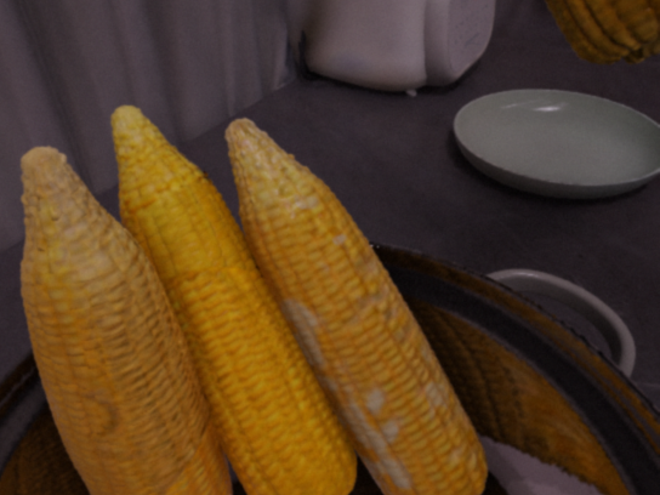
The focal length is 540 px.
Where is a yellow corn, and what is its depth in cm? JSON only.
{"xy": [69, 295], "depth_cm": 15.8}
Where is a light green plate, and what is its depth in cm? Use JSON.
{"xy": [524, 137], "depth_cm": 58.0}
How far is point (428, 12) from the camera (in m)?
0.609
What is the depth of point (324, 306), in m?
0.204
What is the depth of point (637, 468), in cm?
17.2
